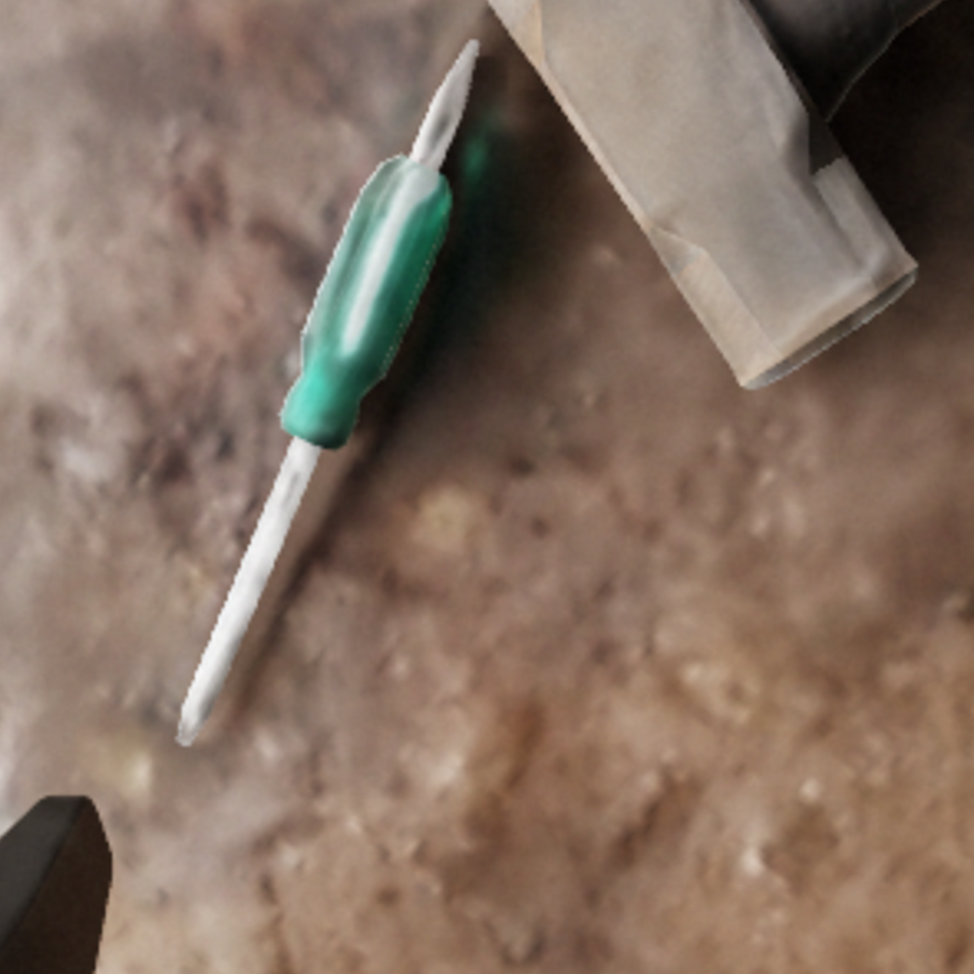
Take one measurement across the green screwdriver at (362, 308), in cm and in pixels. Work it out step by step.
Real size ≈ 16.3 cm
Opposite edges: (181, 744), (475, 40)
Apparent size = √((475 - 181)² + (744 - 40)²) = 763 px
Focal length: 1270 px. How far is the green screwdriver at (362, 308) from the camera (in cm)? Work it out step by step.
Distance = focal length × real size / apparent size = 1270 × 16.3 / 763 = 27.1 cm
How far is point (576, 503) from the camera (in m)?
0.28
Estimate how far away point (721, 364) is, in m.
0.27
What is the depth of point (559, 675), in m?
0.28
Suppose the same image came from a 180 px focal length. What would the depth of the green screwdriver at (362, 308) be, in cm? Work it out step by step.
Distance = focal length × real size / apparent size = 180 × 16.3 / 763 = 3.8 cm
